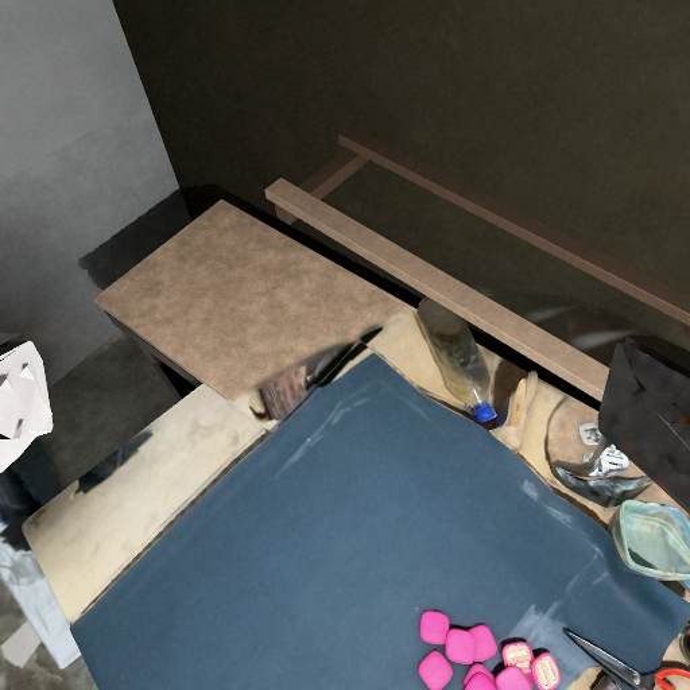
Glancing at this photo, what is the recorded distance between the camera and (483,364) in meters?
0.802

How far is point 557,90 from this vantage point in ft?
1.919

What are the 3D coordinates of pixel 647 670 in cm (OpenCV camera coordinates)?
(40.4, 43.5, 61.2)

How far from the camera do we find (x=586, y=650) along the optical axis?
0.613m

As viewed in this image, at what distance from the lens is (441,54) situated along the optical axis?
641 mm

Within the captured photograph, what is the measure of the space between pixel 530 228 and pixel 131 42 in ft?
3.230

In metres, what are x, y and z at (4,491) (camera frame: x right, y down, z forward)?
(-0.901, 0.387, 1.212)

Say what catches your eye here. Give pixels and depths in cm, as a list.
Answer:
- dark plastic bag [605, 495]: 72.7 cm
- blue mat [206, 608]: 66.9 cm
- red handled scissors [652, 678]: 60.3 cm
- pale green plastic tub [662, 539]: 70.5 cm
- clear bottle [450, 352]: 81.4 cm

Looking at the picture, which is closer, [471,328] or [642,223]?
[642,223]

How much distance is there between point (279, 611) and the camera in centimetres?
66.6

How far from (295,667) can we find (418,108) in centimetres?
84.3

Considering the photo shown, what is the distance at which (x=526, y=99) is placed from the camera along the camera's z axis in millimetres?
614

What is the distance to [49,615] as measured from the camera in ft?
3.542

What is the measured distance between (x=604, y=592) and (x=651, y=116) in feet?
2.093

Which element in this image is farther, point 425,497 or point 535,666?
point 425,497

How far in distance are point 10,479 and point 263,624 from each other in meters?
0.961

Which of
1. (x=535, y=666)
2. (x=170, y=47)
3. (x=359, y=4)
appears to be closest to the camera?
(x=535, y=666)

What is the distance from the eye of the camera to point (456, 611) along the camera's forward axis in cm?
65.9
